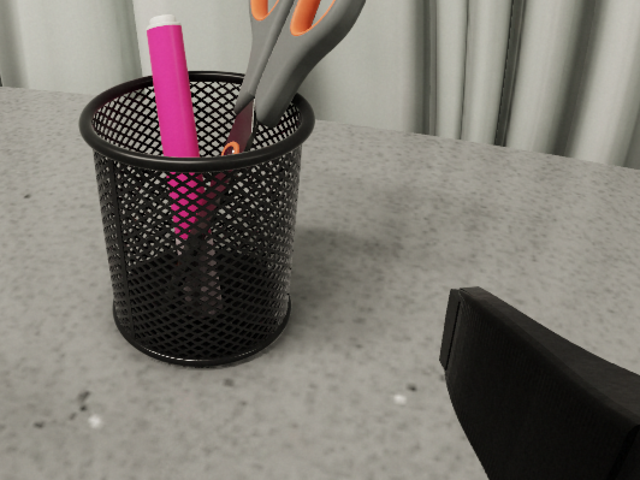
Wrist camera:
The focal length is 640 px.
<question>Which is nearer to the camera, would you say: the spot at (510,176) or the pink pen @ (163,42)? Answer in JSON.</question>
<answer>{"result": "pink pen @ (163,42)"}</answer>
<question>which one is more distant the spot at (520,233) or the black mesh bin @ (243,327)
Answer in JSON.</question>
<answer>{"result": "spot at (520,233)"}</answer>
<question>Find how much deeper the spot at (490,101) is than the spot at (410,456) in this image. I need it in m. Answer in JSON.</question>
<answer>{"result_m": 0.248}</answer>
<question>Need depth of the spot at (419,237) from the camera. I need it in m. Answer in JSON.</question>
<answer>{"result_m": 0.360}</answer>
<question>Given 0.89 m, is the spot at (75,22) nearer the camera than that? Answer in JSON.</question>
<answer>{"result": true}</answer>
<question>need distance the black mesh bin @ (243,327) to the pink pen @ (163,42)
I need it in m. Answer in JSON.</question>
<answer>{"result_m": 0.124}</answer>
